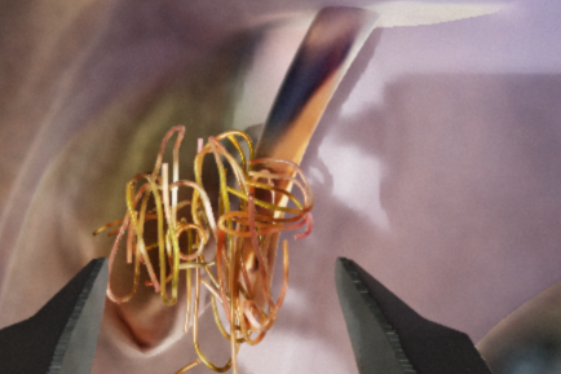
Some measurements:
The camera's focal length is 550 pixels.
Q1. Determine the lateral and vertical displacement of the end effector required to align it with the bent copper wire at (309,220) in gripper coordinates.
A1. 4 cm right, 3 cm down

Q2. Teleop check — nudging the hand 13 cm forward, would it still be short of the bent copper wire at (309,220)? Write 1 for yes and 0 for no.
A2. 0

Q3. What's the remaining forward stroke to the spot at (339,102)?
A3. 12 cm

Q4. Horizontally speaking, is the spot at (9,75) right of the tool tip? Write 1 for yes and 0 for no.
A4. 0

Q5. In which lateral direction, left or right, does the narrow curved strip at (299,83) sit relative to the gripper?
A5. Right

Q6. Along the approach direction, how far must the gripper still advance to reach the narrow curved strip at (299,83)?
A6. 7 cm

